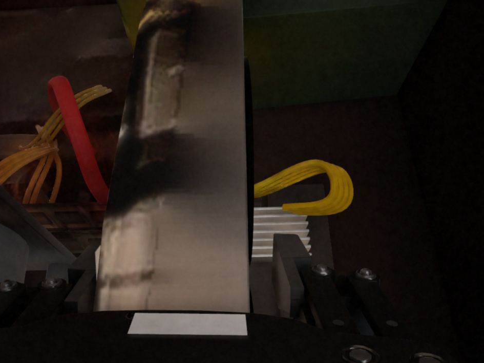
Question: What lateral correction lines the TCP up with the red cable at pixel (89, 166)?
A: left 46mm
B: right 46mm
Answer: A

Question: What lateral correction lines the TCP up with the surface at (213, 110)?
Answer: Right 6mm.

Question: What lateral correction lines the TCP up with the surface at (113, 158)?
A: right 52mm
B: left 52mm
Answer: B

Question: How much reach is still needed along the approach axis to get level with the red cable at pixel (89, 166)?
A: 22mm
B: 106mm
C: 37mm
D: 63mm
Answer: D

Question: how much further forward from the gripper tips to the surface at (113, 158)
A: 132mm
B: 634mm
C: 60mm
D: 289mm
Answer: A

Question: How much more forward travel do the fingers need to be level with the surface at (213, 110)?
Answer: 8mm.

Question: What up/down adjustment of the end effector, in its own frame, centers it on the red cable at pixel (89, 166)?
Answer: Up 18mm.

